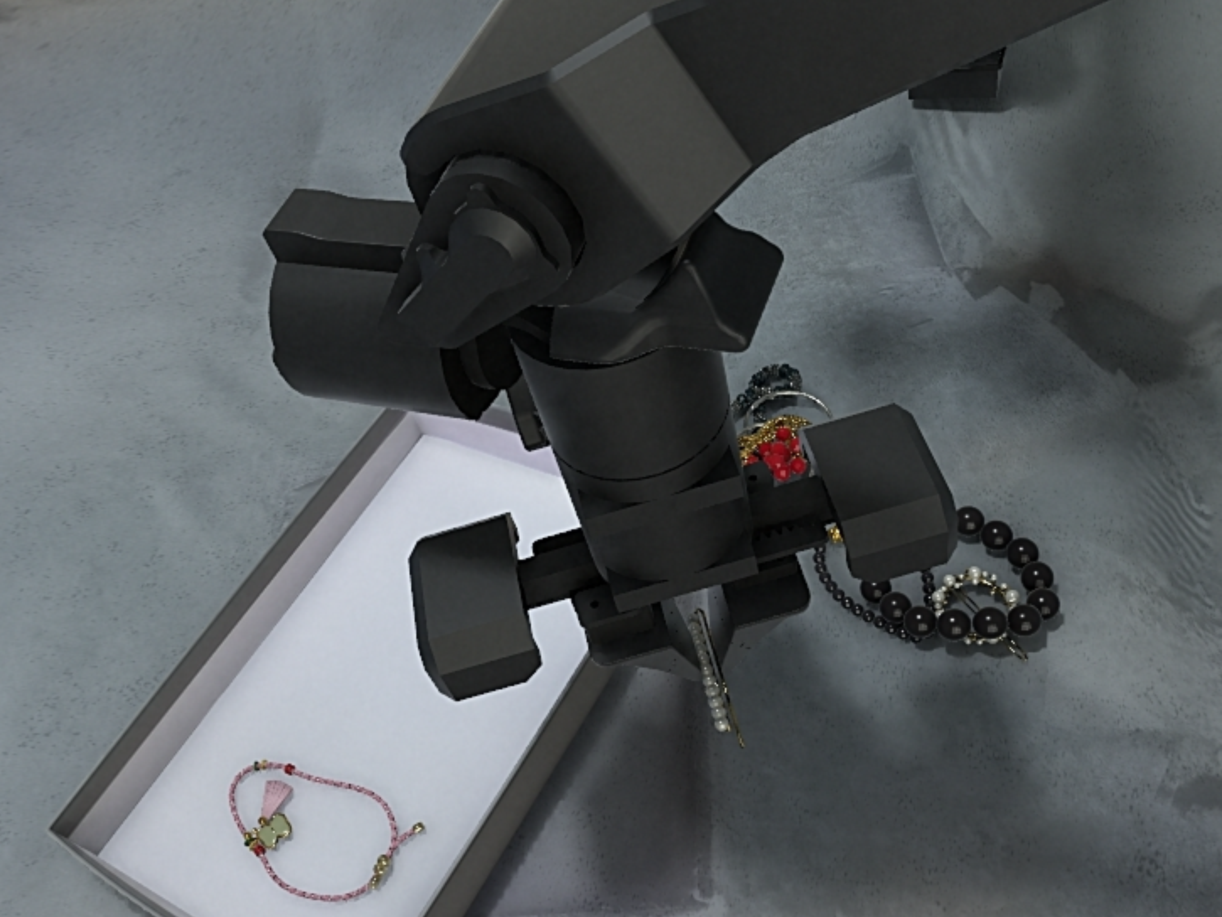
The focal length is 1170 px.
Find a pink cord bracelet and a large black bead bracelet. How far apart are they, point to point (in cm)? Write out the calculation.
Pink cord bracelet: at (267, 833), depth ≈ 56.4 cm
Large black bead bracelet: at (1032, 580), depth ≈ 55.1 cm
Offset across the image ≈ 38.5 cm
Depth offset = 56.4 − 55.1 = 1.3 cm
Straight-line distance = √(offset across the image² + depth offset²) = √(38.5² + 1.3²) = 38.5 cm
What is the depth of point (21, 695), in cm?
66.3
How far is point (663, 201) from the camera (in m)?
0.248
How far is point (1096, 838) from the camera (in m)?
0.487
